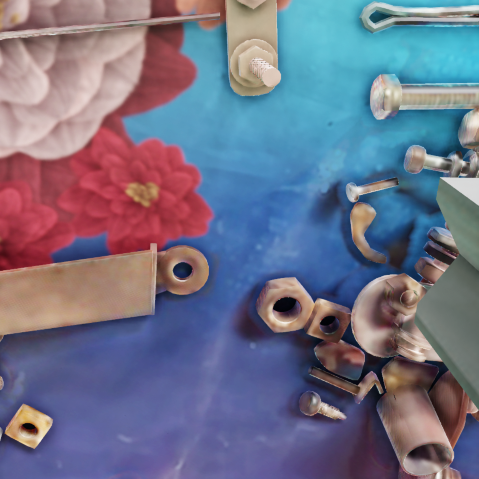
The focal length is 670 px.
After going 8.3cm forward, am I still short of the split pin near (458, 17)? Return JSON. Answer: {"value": true}
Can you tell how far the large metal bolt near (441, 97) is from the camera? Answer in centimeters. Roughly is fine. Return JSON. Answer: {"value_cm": 20}
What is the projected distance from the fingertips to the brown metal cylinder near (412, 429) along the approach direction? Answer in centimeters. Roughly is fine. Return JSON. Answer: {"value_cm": 9}
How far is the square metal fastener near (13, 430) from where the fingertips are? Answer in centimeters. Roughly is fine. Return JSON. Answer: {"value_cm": 18}
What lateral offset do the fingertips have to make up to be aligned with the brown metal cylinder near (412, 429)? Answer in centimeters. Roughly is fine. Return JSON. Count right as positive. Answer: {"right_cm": 9}
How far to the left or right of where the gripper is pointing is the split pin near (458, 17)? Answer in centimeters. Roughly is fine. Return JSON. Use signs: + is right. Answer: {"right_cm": 9}
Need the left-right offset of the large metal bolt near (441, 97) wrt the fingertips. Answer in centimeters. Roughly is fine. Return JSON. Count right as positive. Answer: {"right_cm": 9}
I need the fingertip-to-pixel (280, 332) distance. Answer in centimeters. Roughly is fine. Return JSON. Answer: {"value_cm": 15}
